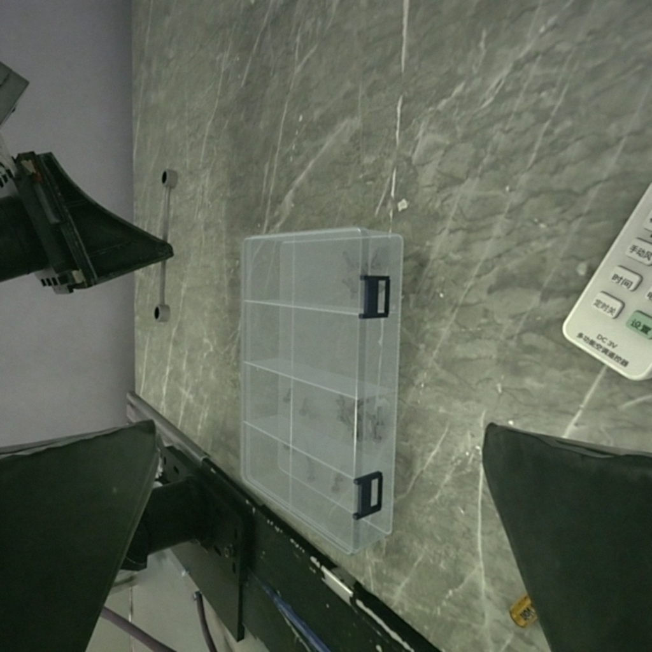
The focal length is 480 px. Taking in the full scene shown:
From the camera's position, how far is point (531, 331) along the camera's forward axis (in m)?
0.223

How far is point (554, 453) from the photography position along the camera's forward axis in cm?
8.9

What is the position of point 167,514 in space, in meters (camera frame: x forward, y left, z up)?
(0.466, 0.155, -0.185)

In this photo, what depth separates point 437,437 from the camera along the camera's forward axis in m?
0.270

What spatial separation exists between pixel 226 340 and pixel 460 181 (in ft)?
0.950

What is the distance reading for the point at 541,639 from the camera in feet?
0.747

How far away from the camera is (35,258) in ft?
1.123

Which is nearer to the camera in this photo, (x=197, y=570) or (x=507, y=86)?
(x=507, y=86)

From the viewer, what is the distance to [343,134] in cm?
31.9

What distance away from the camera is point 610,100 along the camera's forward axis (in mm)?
192

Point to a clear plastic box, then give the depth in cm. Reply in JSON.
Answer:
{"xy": [302, 443], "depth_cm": 31.1}

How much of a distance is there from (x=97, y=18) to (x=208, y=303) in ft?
1.488

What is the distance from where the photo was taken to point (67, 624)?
0.279 feet

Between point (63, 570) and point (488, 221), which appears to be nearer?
point (63, 570)

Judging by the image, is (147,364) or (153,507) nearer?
(153,507)

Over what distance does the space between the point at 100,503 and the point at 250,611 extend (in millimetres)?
422

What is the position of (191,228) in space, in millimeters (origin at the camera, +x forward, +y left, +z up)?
(520, 147, 106)

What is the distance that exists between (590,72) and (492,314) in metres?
0.111
